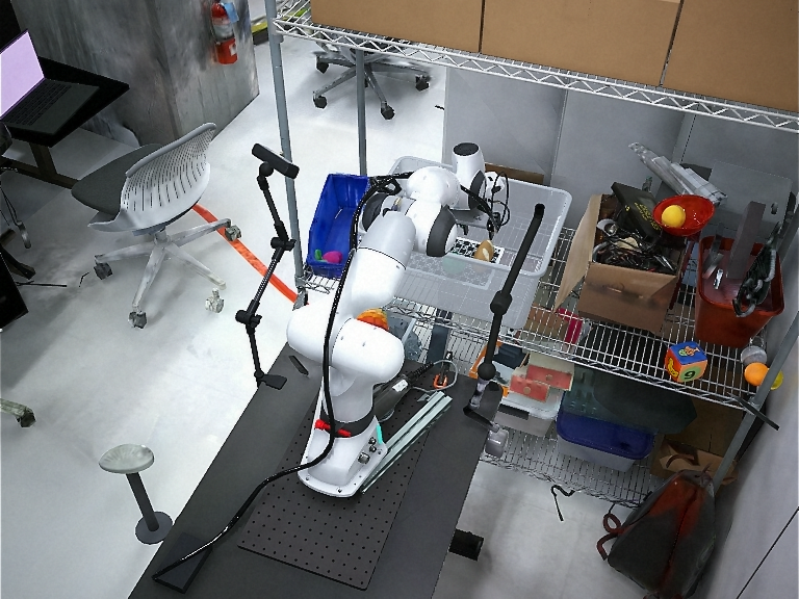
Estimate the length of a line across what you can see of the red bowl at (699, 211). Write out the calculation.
Physical span ≈ 15.6 cm
Edges: (652, 215), (713, 215)
Span in pixels = 713 − 652 = 61 px
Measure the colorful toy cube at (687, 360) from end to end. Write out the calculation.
Physical span ≈ 10.8 cm
Edges: (666, 368), (705, 355)
Span in pixels = √((705 − 666)² + (368 − 355)²) = 41 px
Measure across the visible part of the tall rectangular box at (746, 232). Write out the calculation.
Physical span ≈ 21.1 cm
Edges: (731, 278), (757, 201)
Span in pixels = √((757 − 731)² + (278 − 201)²) = 81 px
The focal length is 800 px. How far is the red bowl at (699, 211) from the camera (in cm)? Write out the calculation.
Distance from the camera = focal length × physical span / span in pixels = 800 × 15.6 / 61 = 204.6 cm
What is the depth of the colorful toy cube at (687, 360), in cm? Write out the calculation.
Distance from the camera = focal length × physical span / span in pixels = 800 × 10.8 / 41 = 210.7 cm
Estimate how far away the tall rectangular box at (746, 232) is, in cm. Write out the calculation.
Distance from the camera = focal length × physical span / span in pixels = 800 × 21.1 / 81 = 208.4 cm
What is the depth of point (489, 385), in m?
2.090
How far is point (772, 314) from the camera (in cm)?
206.5
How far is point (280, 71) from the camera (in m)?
1.946
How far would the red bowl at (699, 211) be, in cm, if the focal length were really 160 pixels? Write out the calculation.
Distance from the camera = focal length × physical span / span in pixels = 160 × 15.6 / 61 = 40.9 cm
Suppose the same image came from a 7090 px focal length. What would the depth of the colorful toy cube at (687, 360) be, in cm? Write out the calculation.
Distance from the camera = focal length × physical span / span in pixels = 7090 × 10.8 / 41 = 1867.6 cm
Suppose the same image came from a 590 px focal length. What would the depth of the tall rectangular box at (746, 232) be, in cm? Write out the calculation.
Distance from the camera = focal length × physical span / span in pixels = 590 × 21.1 / 81 = 153.7 cm
